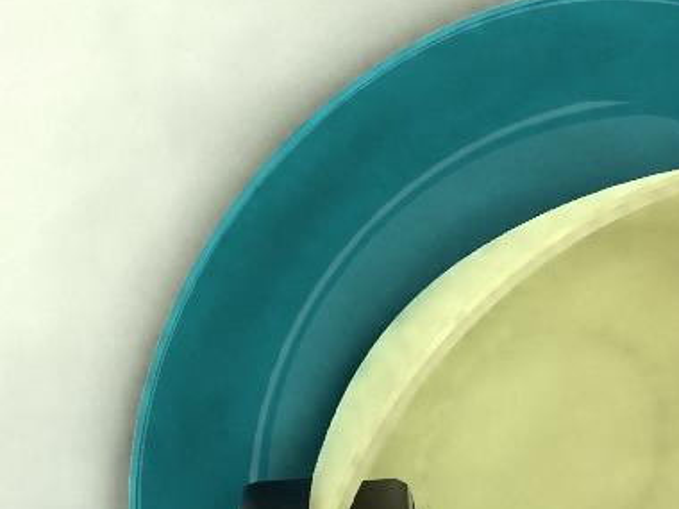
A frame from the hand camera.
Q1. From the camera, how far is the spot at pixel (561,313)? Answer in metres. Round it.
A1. around 0.17 metres

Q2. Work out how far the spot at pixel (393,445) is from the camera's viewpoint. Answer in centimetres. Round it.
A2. around 16 centimetres

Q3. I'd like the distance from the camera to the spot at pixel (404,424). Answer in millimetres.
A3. around 163 millimetres

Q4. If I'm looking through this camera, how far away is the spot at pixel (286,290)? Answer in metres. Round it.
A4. around 0.16 metres

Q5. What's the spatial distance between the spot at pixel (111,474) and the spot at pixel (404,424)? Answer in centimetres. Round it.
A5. around 3 centimetres

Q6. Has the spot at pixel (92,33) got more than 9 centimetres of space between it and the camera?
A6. yes

